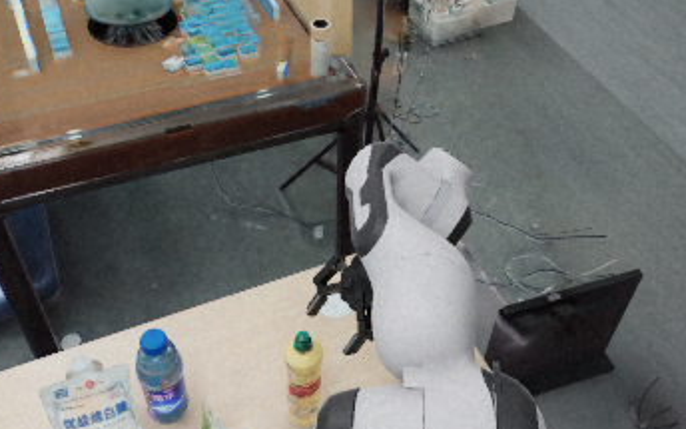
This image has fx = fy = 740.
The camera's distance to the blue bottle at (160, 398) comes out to 1.19 metres.
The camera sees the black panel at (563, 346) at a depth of 2.04 metres.
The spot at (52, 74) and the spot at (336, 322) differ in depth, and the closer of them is the spot at (336, 322).
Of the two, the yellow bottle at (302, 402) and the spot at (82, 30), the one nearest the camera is the yellow bottle at (302, 402).
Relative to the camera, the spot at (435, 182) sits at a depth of 0.99 metres.
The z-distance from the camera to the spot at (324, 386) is 1.32 metres.
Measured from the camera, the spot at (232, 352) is 1.36 metres away.
